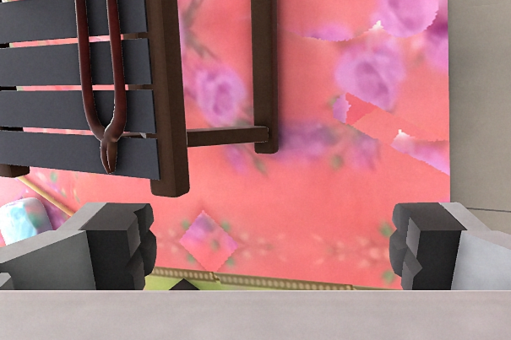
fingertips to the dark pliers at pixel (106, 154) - 11.3 inches
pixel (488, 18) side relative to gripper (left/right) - right
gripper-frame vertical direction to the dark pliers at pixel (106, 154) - down
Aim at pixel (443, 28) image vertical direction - up
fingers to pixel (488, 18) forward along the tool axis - 14.3 inches
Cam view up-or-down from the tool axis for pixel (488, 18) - up
